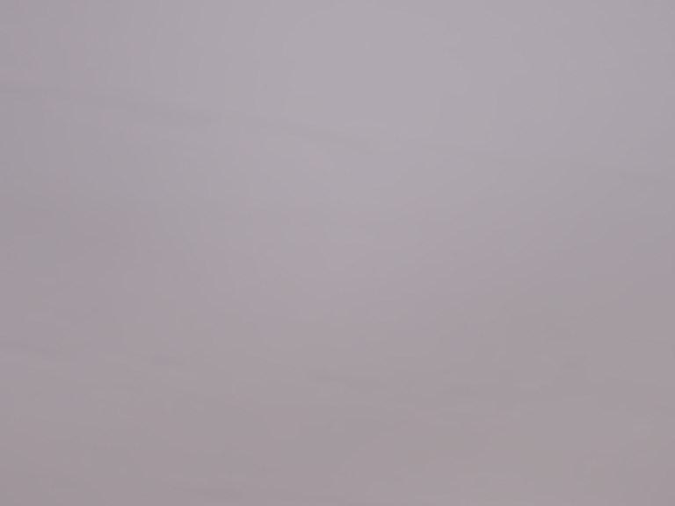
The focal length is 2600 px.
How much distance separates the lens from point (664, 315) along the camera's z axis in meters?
0.719

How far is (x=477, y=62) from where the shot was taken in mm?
643

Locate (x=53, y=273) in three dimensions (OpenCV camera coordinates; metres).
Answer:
(-0.074, 0.005, 0.677)

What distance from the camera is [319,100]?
645 mm

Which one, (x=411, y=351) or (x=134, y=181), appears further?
(x=411, y=351)

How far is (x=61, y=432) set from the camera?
2.366 ft

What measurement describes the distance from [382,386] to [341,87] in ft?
0.373

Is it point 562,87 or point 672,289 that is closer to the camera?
point 562,87

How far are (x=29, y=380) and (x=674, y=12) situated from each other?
0.661 ft

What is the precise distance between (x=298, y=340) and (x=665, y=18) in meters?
0.139

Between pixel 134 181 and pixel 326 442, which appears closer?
pixel 134 181

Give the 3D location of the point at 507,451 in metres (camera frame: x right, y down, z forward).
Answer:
(0.049, 0.057, 0.752)

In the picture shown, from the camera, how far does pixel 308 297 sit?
69.5cm

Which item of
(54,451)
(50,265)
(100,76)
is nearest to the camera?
(100,76)

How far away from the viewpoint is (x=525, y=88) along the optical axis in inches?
25.64

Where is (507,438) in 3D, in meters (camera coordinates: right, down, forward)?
(0.049, 0.053, 0.748)

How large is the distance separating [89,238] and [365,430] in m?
0.112

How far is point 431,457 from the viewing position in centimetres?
74.9

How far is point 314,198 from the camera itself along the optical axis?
2.196 ft

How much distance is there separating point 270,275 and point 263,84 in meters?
0.067

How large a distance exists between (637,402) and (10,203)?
197mm

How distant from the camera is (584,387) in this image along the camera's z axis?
2.415 feet

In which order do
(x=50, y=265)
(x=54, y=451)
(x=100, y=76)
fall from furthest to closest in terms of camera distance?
(x=54, y=451) > (x=50, y=265) > (x=100, y=76)
